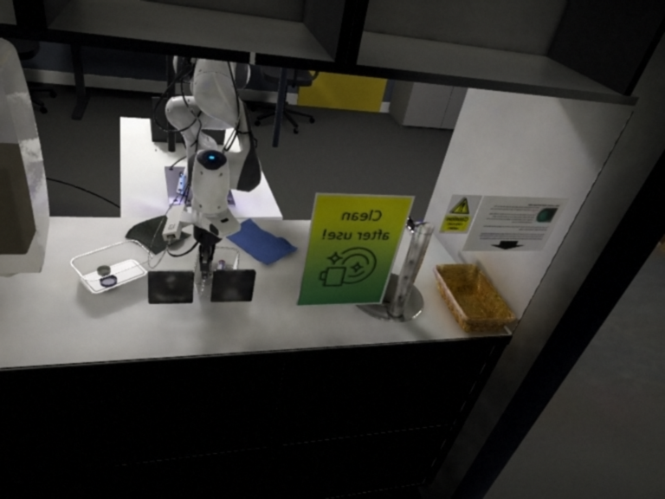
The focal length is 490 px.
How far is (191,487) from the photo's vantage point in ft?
4.694

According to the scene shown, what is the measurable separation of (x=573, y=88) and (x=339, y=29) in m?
0.485

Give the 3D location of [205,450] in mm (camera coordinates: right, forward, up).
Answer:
(-348, 1339, -553)

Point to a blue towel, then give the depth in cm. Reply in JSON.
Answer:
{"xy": [256, 248], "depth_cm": 148.1}

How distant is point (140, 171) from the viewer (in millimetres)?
2017

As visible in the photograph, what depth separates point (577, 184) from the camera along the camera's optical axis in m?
1.135

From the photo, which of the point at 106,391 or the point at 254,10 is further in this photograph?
the point at 106,391

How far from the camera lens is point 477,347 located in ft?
4.463

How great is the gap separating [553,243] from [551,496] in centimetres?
132.5

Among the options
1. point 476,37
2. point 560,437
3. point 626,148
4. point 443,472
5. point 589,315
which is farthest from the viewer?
point 560,437

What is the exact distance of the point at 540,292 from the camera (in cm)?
125.7

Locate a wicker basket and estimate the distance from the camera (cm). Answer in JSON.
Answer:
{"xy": [457, 284], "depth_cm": 149.3}

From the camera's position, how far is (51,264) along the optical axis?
127.2 cm

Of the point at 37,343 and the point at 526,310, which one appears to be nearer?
the point at 37,343

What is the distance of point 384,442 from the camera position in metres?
1.544

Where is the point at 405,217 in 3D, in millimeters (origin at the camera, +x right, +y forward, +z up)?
(153, 1018, 68)

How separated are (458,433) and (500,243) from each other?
0.801 m

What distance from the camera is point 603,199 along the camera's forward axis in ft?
3.510

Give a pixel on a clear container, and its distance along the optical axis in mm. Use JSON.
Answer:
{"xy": [125, 267], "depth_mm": 1311}

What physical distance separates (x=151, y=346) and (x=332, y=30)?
2.550 feet
